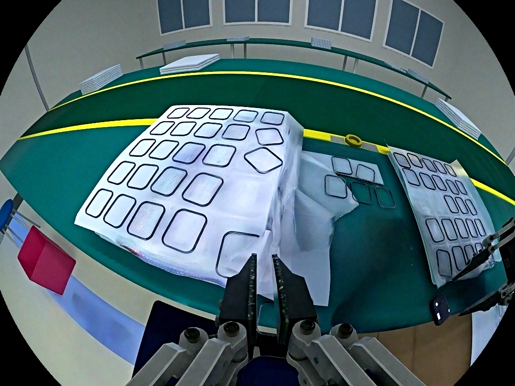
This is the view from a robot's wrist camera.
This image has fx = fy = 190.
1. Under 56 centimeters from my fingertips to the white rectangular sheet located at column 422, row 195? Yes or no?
Yes.
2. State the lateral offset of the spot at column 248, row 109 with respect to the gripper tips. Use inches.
Left 0.8 inches.
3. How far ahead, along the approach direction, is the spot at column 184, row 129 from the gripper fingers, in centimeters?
Approx. 18.8 centimeters.
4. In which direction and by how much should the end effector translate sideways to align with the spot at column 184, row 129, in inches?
Left 4.8 inches.
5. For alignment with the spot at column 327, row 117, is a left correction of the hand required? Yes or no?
No.
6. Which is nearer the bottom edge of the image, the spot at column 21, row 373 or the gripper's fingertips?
The spot at column 21, row 373.
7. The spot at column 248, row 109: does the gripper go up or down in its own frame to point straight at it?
Up.
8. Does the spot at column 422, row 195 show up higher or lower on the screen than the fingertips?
Higher.
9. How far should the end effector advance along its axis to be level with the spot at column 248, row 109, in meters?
Approx. 0.240 meters.
